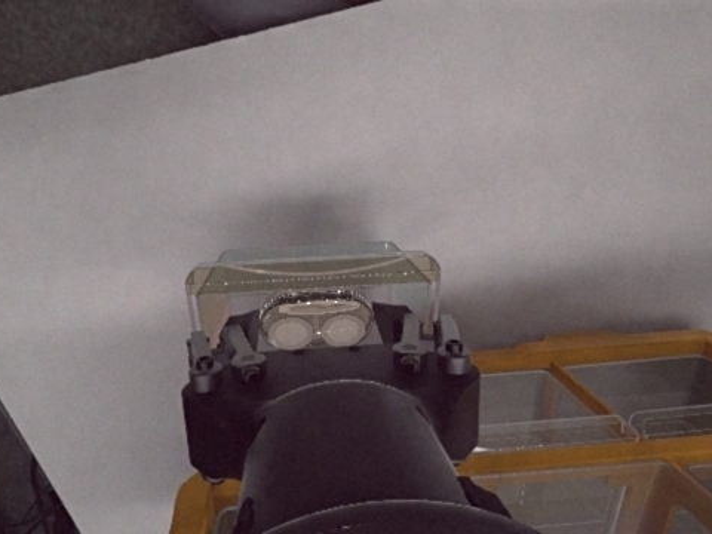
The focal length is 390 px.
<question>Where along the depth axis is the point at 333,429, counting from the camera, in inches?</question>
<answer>2.9</answer>
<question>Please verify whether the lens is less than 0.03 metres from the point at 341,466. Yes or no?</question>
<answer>No.</answer>
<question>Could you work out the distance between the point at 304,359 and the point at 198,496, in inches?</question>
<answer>4.4</answer>
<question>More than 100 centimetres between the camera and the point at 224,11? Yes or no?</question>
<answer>No.</answer>
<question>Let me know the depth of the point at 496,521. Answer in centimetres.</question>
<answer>4.5</answer>
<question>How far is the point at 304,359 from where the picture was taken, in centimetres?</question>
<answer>13.3</answer>
